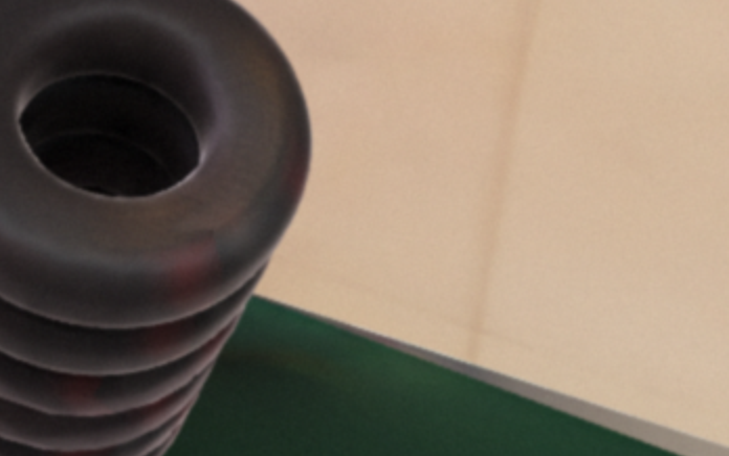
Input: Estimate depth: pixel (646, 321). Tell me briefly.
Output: That's 140cm.
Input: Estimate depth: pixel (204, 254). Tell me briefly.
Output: That's 19cm.
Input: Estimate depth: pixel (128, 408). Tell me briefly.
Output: That's 23cm.
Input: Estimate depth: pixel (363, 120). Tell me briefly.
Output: That's 142cm.
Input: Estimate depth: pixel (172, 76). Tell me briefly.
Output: That's 21cm.
